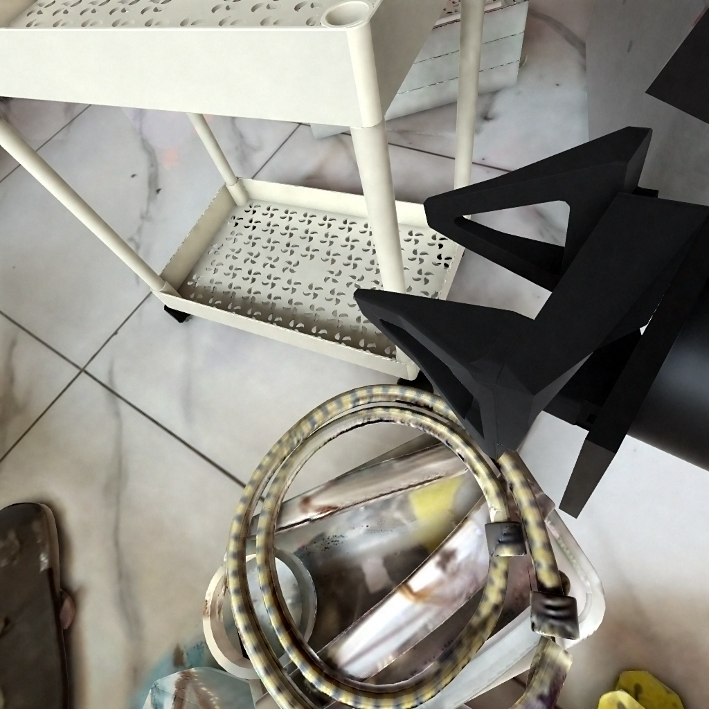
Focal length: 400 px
<question>How far is the white bottom tray near (234, 197) from me, looking through this camera? (in mm)</question>
<answer>538 millimetres</answer>
<question>Looking at this photo, is the point at (686, 302) farther from the camera than the point at (376, 474)? (yes/no)</question>
<answer>No</answer>
<question>At what distance from the camera does the point at (614, 274) appear? (in mm)</question>
<answer>102 millimetres</answer>
<question>How far do you reckon the point at (614, 274) is from the white bottom tray near (234, 197)? (in mm)</question>
<answer>527 millimetres</answer>
<question>Is it the point at (615, 27) or the point at (196, 102) that's closer to the camera?</question>
<answer>The point at (196, 102)</answer>
<question>Say the depth of the point at (454, 659). (in mm)</question>
<answer>170 millimetres</answer>
<question>Quick one: depth of the point at (309, 426)? (in mm)</question>
<answer>213 millimetres</answer>
